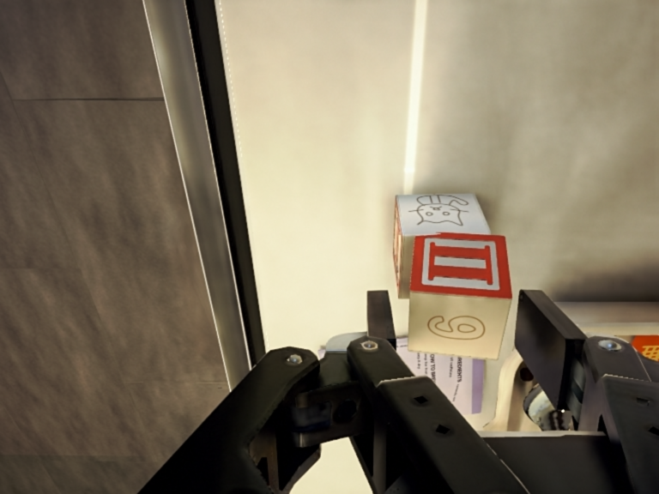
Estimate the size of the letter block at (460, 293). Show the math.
Physical span ≈ 4.1 cm
Edge pixels: (456, 356), (465, 233)
Span in the image = √((465 - 456)² + (356 - 233)²) = 123 px
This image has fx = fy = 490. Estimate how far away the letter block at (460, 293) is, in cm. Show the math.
Depth = focal length × physical span / span in the image = 490 × 4.1 / 123 = 16.3 cm
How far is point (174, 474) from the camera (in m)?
0.083
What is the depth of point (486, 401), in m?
0.259
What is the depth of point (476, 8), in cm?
15.2
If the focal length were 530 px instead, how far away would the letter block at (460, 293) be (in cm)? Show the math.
Depth = focal length × physical span / span in the image = 530 × 4.1 / 123 = 17.7 cm
